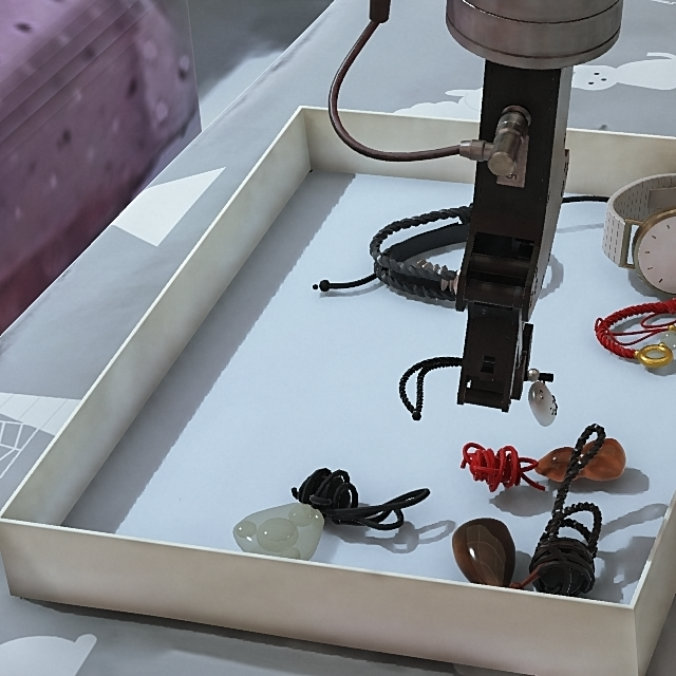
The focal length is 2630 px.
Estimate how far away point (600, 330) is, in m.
1.08
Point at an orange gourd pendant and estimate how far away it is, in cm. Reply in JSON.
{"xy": [494, 471], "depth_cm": 98.2}
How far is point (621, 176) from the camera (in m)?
1.18
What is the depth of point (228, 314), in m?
1.13
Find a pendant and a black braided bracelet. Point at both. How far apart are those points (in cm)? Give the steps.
Pendant: pixel (537, 395), depth ~ 94.1 cm
Black braided bracelet: pixel (414, 279), depth ~ 112.6 cm
Offset across the image ~ 6.0 cm
Depth offset = 112.6 - 94.1 = 18.5 cm
Straight-line distance = sqrt(offset across the image**2 + depth offset**2) = sqrt(6.0**2 + 18.5**2) = 19.4 cm
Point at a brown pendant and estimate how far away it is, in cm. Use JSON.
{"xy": [573, 561], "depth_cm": 93.2}
